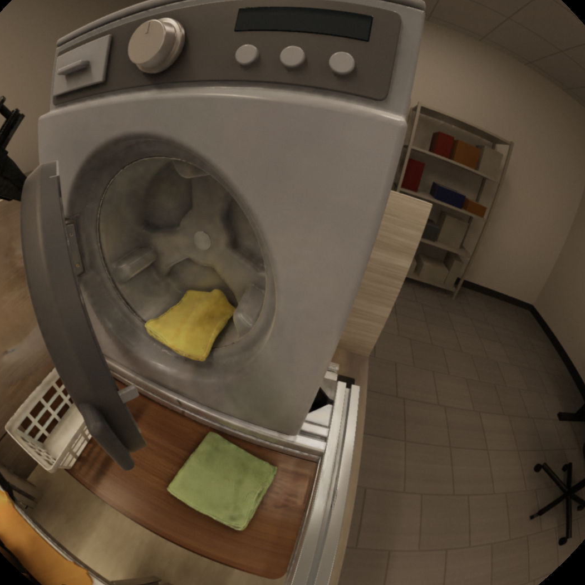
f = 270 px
* **farther of the washing machine door at pixel [117, 423] and the yellow cloth at pixel [209, 312]:** The yellow cloth.
* **the washing machine dial at pixel [153, 41] z distance from camera:** 11.6 centimetres.
* **measured depth of the green cloth at pixel [224, 483]:** 27.0 centimetres.
* **camera-nearest of the washing machine soap drawer at pixel [90, 58] and the spot at [209, 456]:** The washing machine soap drawer at pixel [90, 58].
* **3D dist the white basket at pixel [60, 442] to the yellow cloth at pixel [209, 312]:** 30.1 centimetres.
* **the spot at [190, 113] distance from viewpoint:** 14.7 centimetres.
* **the white basket at pixel [60, 442] distance from viewpoint:** 23.9 centimetres.
